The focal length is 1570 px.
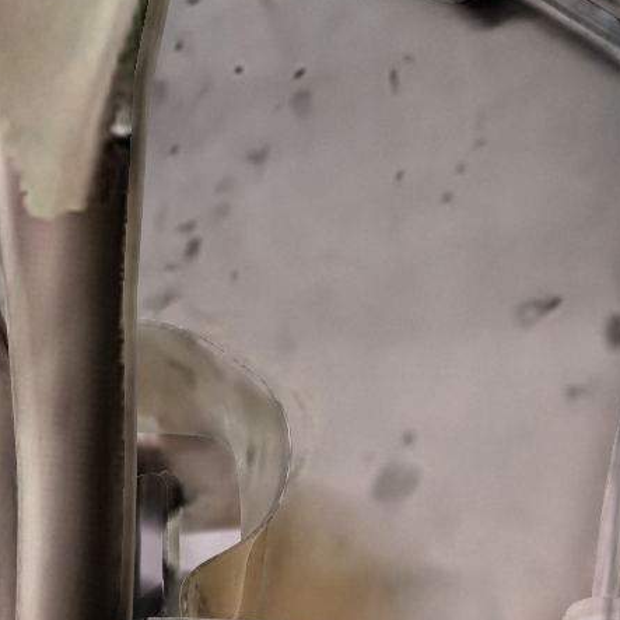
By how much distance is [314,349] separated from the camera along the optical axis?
1.428ft

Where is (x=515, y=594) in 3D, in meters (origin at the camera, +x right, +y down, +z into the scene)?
(0.048, 0.067, 0.377)

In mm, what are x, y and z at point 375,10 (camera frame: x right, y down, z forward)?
(20, -91, 479)

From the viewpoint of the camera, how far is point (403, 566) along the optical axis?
1.291 feet

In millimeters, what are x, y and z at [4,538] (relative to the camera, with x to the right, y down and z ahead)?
(-30, 22, 152)

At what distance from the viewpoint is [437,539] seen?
15.45 inches

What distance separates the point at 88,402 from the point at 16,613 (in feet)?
0.071

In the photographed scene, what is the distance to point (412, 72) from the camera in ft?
1.516

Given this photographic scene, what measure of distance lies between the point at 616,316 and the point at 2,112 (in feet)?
0.876

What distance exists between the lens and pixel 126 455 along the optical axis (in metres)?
0.150

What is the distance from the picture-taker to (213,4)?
1.691 feet

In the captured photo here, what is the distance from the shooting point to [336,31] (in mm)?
483

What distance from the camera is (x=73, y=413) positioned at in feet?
0.489

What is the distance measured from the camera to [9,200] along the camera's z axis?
0.496 ft

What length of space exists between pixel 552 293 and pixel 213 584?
11.6 centimetres
